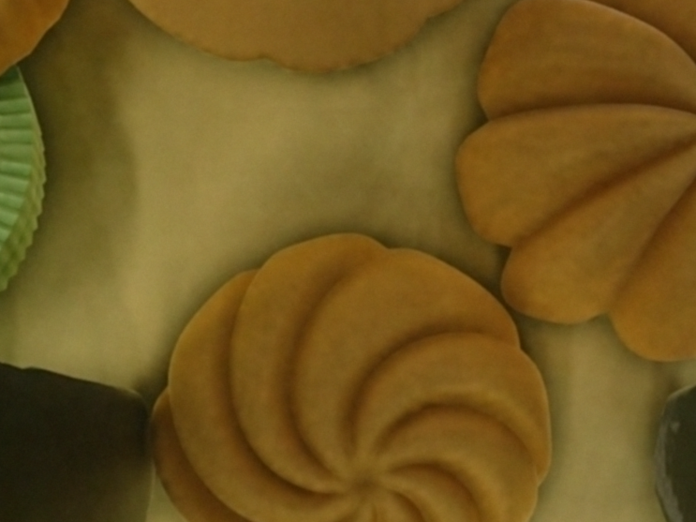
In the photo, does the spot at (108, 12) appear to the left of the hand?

Yes.

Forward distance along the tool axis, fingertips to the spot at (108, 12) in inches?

0.9

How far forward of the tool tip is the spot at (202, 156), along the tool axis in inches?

0.7

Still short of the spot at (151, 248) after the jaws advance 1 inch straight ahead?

No.

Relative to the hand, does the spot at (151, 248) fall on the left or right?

left

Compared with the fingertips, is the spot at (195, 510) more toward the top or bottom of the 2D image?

Bottom.

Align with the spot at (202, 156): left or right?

left

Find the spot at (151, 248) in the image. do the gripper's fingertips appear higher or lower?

Lower.

